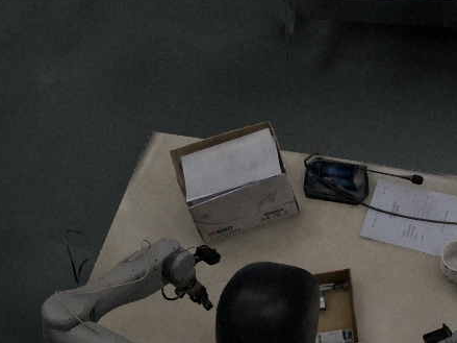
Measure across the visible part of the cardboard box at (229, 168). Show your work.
Physical size ≈ 32.3 cm
Endpoints: (218, 134), (249, 230)
Size in the image = √((249 - 218)² + (230 - 134)²) = 101 px
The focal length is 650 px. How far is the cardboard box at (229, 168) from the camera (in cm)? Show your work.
Depth = focal length · physical size / size in the image = 650 · 32.3 / 101 = 207.9 cm
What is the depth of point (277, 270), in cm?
105.8
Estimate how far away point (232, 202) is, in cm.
197.8
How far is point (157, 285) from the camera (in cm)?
159.8
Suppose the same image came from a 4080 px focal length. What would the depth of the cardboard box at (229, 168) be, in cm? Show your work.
Depth = focal length · physical size / size in the image = 4080 · 32.3 / 101 = 1304.8 cm
